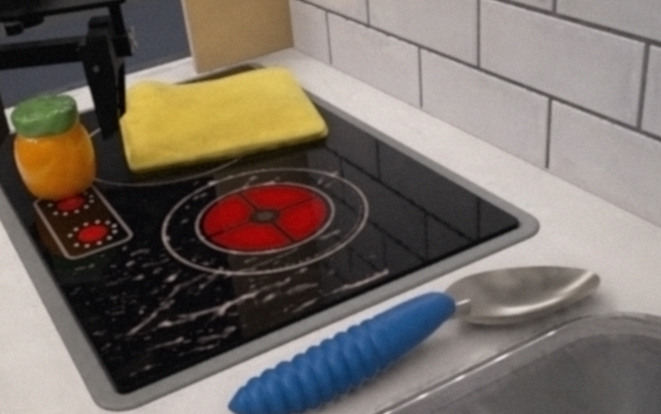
Q1. Looking at this photo, what's the depth of the yellow cloth @ (162, 116)? Give it in metres. A rough figure will do. Digits only.
A1. 0.49

Q2. How much farther off is pixel (419, 44) than pixel (34, 155)? Give it in metres. A rough figure will do. Digits only.
A2. 0.06

Q3. Along the viewing direction, how far away is pixel (108, 168)? Give it in metres. A rough figure will do. Digits only.
A3. 0.45

